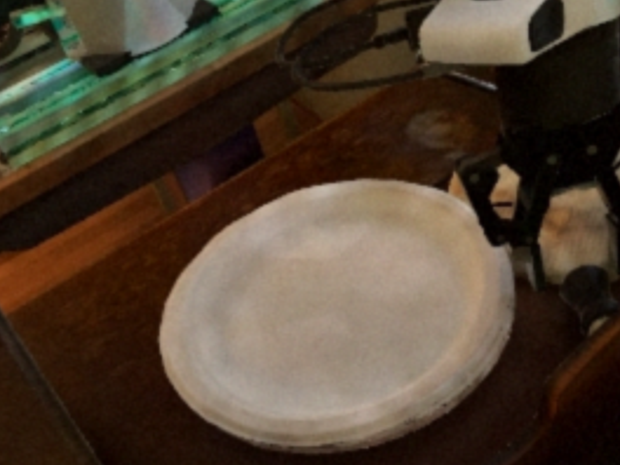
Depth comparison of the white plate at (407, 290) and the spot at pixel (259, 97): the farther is the spot at pixel (259, 97).
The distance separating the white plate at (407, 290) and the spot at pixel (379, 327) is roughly four centimetres.
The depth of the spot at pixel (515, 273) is sixty-two centimetres.
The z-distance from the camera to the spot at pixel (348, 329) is sixty centimetres.
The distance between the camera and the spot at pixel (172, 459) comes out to fifty-eight centimetres.
